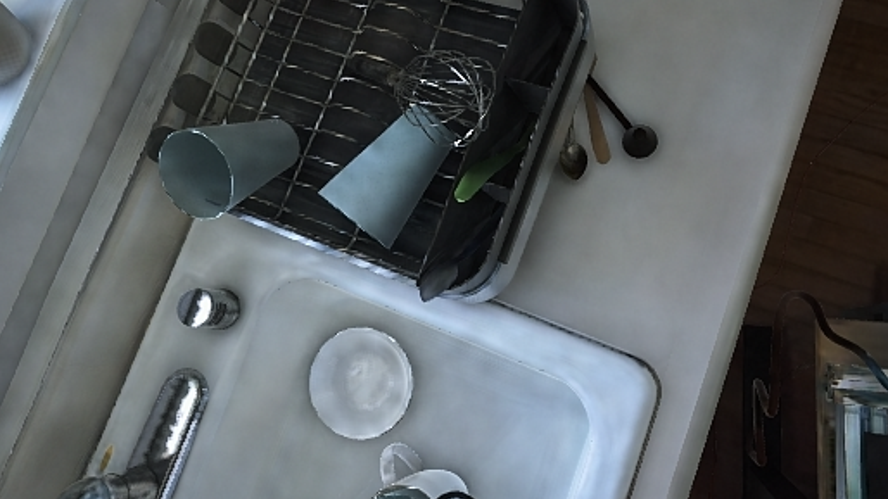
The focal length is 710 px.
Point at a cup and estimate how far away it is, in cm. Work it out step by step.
Location: (227, 154)
Edge pixels: (160, 177), (295, 162)
Size in the image = √((295 - 160)² + (177 - 162)²) = 136 px
Real size ≈ 13.4 cm
Distance from the camera = focal length × real size / size in the image = 710 × 13.4 / 136 = 70.0 cm
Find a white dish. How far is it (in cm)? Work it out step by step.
Location: (361, 380)
Edge pixels: (361, 328), (361, 438)
Size in the image = 438 - 328 = 110 px
Real size ≈ 13.6 cm
Distance from the camera = focal length × real size / size in the image = 710 × 13.6 / 110 = 87.8 cm
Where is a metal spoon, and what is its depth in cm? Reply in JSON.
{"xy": [577, 152], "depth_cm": 75.5}
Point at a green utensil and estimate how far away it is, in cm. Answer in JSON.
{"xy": [479, 178], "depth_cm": 62.0}
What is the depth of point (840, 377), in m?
0.737
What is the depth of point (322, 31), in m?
0.839
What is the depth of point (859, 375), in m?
0.733
